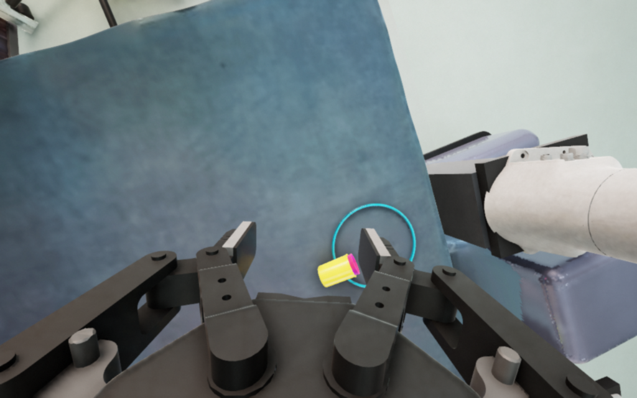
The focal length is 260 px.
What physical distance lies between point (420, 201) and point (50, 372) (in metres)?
0.45

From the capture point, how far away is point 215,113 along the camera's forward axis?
0.38 meters

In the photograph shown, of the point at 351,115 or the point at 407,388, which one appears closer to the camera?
the point at 407,388

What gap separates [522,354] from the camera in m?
0.07

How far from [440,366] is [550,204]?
15.75 inches

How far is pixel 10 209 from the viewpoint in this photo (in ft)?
1.16

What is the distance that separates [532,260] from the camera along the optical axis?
508 millimetres

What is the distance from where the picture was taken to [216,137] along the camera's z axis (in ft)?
1.25

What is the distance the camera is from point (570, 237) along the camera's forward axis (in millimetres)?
330

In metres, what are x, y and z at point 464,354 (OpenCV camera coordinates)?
(0.048, 0.051, 0.084)

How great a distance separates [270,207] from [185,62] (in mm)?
243

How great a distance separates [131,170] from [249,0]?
0.986ft

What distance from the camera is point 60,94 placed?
1.150ft

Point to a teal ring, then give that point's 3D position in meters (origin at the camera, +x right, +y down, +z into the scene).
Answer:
(376,204), at (0.094, 0.010, 0.419)

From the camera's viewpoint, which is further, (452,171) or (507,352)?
(452,171)

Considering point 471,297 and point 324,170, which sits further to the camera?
point 324,170

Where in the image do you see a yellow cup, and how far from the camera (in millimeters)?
[341,270], 383 millimeters

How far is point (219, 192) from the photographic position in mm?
390

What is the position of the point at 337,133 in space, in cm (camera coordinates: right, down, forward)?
(3.0, -10.4, 40.6)
